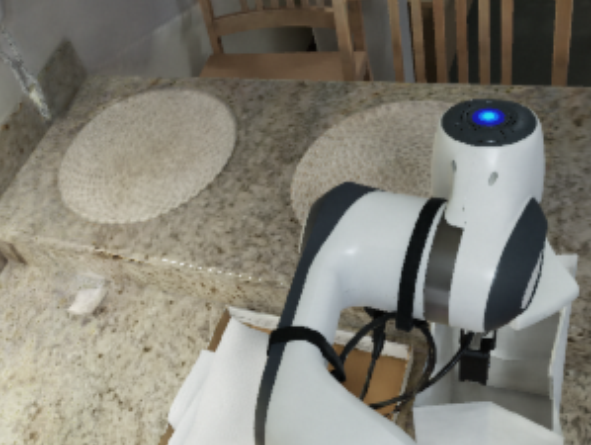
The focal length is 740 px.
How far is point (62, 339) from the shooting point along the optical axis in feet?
4.493

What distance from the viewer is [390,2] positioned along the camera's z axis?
1.613 metres

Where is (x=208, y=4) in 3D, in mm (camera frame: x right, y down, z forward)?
(-253, -624, 2108)

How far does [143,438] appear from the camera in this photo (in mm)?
1200

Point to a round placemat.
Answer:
(184, 157)

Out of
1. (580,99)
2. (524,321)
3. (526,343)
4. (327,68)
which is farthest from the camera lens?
(327,68)

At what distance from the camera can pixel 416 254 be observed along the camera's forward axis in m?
0.564

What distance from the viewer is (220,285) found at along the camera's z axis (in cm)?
130.3

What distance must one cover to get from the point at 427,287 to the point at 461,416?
283 mm

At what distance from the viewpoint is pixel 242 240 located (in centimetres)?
128.2

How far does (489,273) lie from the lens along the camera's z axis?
54.9 centimetres

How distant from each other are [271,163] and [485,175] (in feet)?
2.776

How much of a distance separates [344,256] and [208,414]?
627 mm

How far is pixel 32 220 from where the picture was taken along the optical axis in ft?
4.700

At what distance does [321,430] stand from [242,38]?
2193 millimetres

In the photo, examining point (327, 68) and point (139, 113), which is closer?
point (139, 113)

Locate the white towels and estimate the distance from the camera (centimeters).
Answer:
(186,406), 116.2 centimeters

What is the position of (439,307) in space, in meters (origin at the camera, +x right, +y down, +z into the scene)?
(0.105, 0.064, 0.571)

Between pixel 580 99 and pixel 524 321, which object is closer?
pixel 524 321
